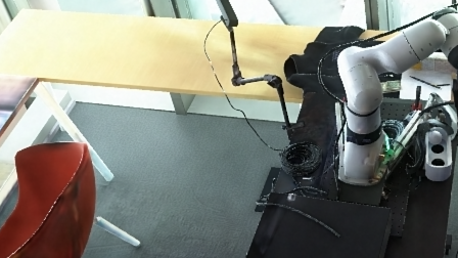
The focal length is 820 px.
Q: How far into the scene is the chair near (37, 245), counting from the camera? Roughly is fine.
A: The depth is 3.0 m.
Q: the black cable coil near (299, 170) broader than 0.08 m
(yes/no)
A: yes
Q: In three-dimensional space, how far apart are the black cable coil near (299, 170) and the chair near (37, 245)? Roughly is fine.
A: ~1.0 m
